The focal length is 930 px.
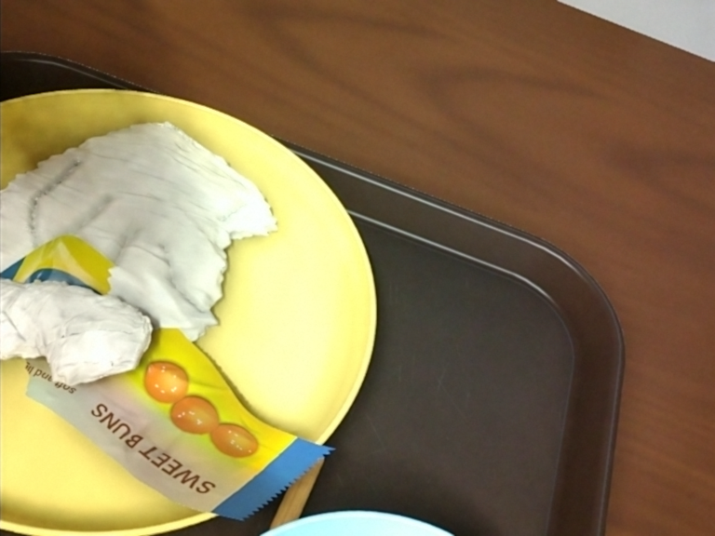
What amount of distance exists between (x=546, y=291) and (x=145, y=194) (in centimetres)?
16.8

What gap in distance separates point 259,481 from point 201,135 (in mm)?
160

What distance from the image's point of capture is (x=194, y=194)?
0.358 m

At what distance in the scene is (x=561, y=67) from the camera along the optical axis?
493mm

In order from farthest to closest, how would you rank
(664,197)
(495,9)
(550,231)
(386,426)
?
(495,9) > (664,197) > (550,231) > (386,426)

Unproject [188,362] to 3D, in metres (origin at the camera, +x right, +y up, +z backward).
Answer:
(-0.059, -0.033, -0.321)

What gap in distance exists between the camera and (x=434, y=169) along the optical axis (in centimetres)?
42.5

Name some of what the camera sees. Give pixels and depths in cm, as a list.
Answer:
- small crumpled white tissue (38,314): 30.7 cm

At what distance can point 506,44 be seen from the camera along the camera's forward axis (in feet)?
1.622

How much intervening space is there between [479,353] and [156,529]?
0.148 meters

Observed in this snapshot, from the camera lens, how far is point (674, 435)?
36.6 cm

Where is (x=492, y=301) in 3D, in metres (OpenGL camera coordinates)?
(0.055, -0.014, -0.380)

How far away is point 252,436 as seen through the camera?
0.298 m

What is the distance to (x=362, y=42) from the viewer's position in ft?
1.539

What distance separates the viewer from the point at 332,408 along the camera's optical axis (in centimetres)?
31.7

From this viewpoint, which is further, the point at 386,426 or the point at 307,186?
the point at 307,186

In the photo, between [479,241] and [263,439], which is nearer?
[263,439]

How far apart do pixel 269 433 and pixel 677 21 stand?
355 millimetres
